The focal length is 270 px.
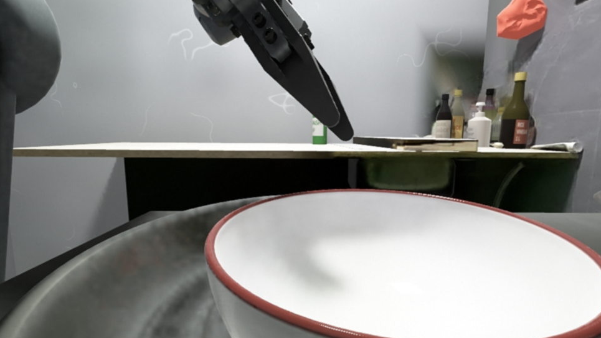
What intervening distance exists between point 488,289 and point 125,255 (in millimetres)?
119

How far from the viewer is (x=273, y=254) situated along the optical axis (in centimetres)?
9.4

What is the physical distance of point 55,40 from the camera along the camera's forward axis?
0.258m

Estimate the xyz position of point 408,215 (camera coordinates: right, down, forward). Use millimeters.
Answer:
(43, 18, 107)

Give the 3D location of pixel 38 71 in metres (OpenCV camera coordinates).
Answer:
(-0.226, -0.085, 0.252)

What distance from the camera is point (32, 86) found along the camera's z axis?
254mm

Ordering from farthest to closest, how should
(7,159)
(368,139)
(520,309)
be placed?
(368,139)
(7,159)
(520,309)

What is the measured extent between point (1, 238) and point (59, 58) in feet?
0.557

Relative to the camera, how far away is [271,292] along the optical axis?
82 millimetres

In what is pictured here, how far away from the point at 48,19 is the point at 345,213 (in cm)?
31.6

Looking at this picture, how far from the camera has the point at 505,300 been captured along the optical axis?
0.071m

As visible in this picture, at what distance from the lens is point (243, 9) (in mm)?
121

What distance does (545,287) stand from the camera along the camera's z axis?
0.063 m

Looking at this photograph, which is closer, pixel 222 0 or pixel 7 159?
pixel 222 0

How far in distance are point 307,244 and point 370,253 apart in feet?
0.081

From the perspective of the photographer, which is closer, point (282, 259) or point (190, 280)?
point (282, 259)

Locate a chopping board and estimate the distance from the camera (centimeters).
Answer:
(433, 143), 82.3 centimeters

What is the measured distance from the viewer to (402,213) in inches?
4.25
